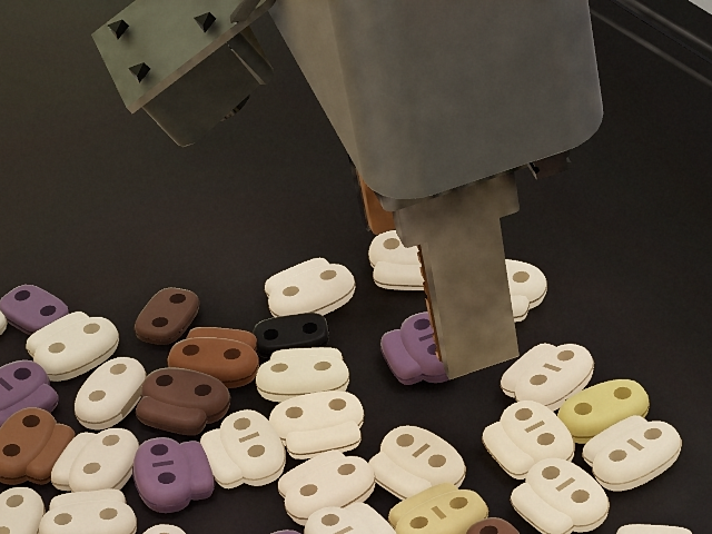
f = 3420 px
- the yellow green oval token at [584, 416] z distance from camera: 70.8 cm.
- pixel [561, 55] camera range: 61.0 cm.
- pixel [238, 204] distance from lens: 78.7 cm.
- estimated depth of the cream white oval token at [555, 505]: 68.9 cm.
- camera depth of pixel [172, 467]: 70.8 cm.
